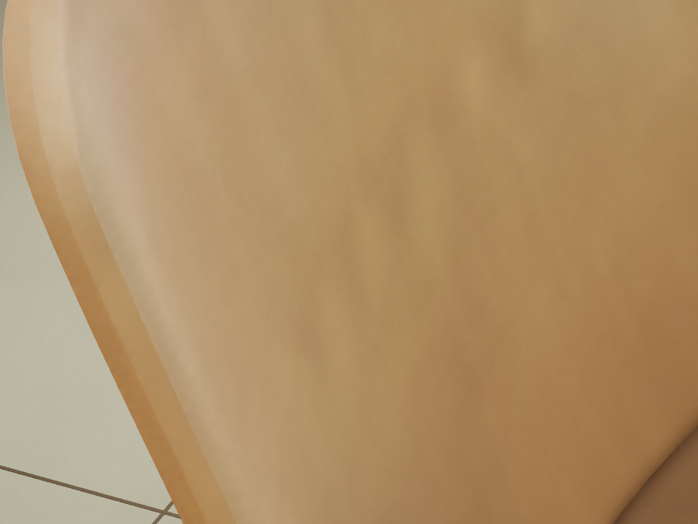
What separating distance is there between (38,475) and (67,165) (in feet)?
4.13

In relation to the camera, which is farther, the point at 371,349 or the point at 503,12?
the point at 503,12

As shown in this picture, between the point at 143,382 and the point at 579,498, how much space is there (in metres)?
0.35

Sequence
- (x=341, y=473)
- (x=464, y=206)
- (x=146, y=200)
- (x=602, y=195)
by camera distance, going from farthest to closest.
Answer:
(x=602, y=195) → (x=464, y=206) → (x=341, y=473) → (x=146, y=200)

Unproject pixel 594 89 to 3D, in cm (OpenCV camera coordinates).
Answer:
(10.4, -7.3, 120.1)

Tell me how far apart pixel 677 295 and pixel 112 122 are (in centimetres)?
42.6

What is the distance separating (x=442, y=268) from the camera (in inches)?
44.48

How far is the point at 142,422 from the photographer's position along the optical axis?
931 millimetres

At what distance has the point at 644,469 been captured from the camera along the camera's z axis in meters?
1.26

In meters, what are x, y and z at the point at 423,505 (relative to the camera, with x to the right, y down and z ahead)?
(0.029, 0.094, 1.106)

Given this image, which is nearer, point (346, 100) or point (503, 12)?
point (346, 100)

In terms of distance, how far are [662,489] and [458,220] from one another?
0.633ft

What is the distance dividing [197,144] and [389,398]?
0.17 meters

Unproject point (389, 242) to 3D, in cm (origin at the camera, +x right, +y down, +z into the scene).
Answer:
(1.6, -0.7, 109.4)

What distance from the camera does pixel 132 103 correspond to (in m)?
0.92

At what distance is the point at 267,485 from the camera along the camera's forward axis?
967 mm

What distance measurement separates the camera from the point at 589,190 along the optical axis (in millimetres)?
1209

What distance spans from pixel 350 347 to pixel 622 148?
0.701ft

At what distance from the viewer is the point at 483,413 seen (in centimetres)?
115.7

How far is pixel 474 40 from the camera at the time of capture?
1.14 meters

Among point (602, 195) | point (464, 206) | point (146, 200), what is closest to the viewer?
point (146, 200)

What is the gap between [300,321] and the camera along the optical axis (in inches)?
40.26

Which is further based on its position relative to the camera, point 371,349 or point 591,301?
point 591,301
